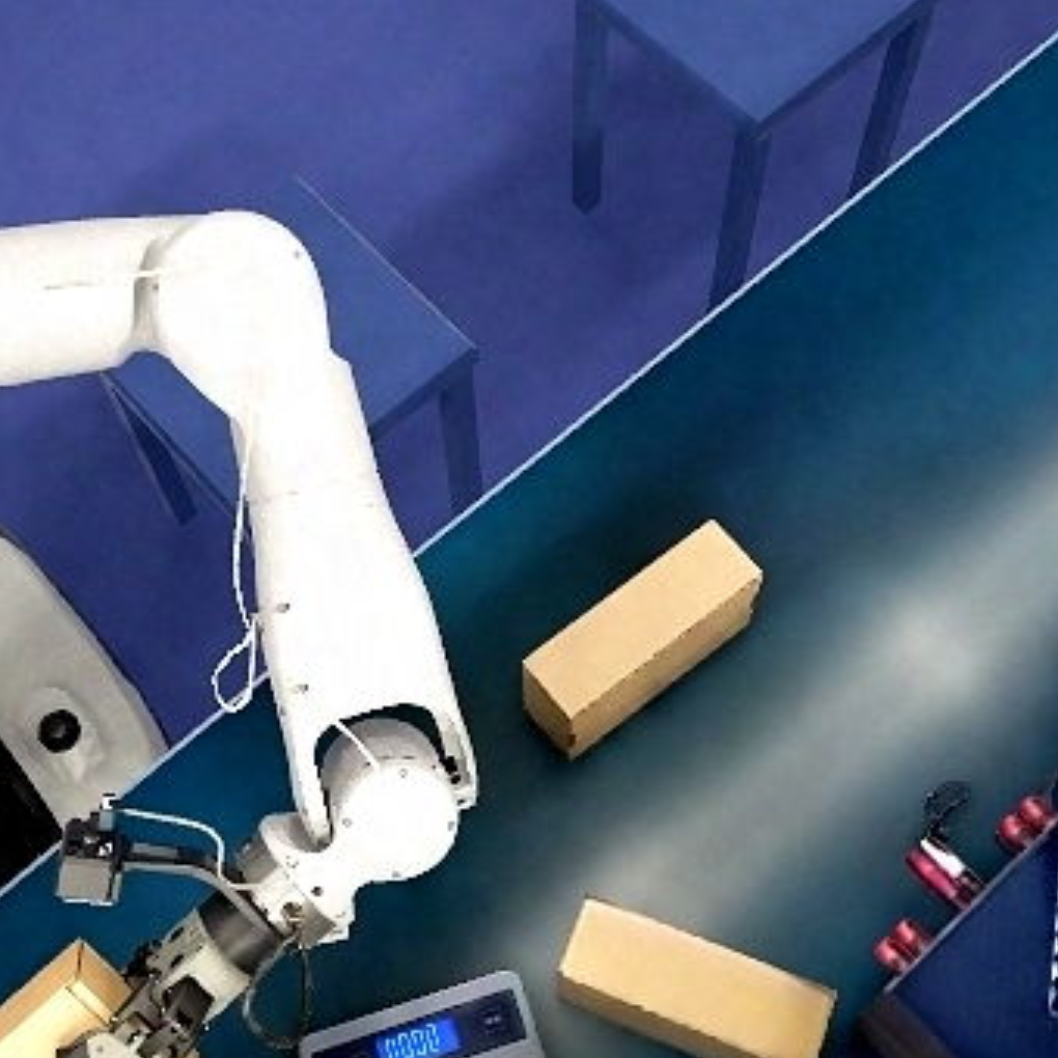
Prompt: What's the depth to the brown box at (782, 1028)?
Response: By my estimate, the brown box at (782, 1028) is 110.6 centimeters from the camera.

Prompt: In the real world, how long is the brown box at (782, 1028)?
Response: The longest measurement of the brown box at (782, 1028) is around 18.4 centimeters.

